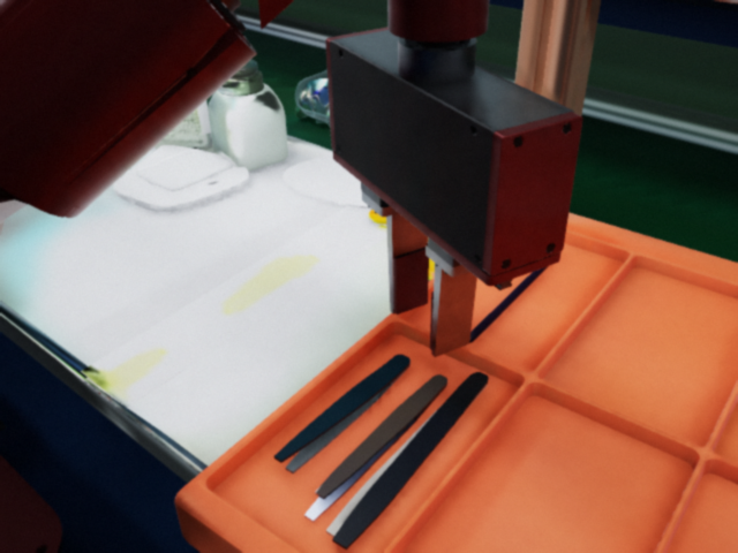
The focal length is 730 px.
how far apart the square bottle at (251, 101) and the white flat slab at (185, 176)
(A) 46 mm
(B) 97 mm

B

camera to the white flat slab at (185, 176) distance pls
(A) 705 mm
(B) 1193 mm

A

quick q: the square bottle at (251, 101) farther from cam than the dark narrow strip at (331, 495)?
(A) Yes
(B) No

A

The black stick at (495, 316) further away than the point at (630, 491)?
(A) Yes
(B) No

A

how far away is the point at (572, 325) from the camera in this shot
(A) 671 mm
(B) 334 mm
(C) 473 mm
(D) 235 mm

C

